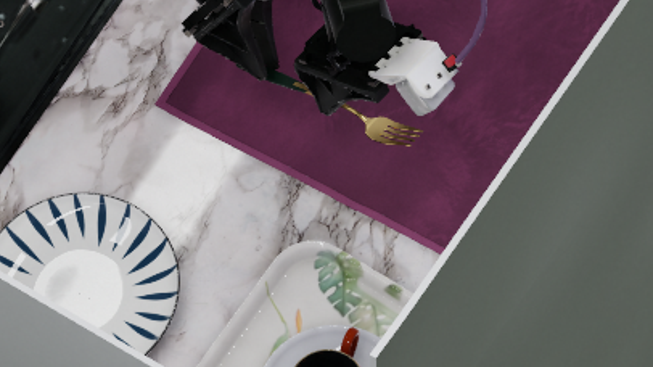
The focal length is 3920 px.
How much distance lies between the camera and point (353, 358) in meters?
3.911

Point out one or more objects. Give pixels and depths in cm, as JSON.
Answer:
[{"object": "gold fork", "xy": [377, 126], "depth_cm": 388.0}]

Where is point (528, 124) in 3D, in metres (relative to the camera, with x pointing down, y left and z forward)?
(-0.060, -0.207, 4.024)

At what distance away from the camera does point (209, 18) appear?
3869 millimetres

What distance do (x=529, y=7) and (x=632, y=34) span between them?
1.273m

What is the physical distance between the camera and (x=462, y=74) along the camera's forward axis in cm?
405.0

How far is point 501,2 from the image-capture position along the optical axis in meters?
4.082

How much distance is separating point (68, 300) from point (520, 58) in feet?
1.745

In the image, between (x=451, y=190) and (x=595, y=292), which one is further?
(x=451, y=190)

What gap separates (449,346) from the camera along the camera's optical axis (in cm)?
281.3

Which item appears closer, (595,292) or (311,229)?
(595,292)

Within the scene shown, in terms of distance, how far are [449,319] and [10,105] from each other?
136.4 centimetres

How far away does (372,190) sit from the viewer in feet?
13.122

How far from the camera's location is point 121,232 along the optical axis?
398.0cm

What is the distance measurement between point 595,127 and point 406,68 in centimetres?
88.4

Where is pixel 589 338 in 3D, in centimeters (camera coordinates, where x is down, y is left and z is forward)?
(12.8, -21.8, 324.7)

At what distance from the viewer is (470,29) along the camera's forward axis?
13.355ft
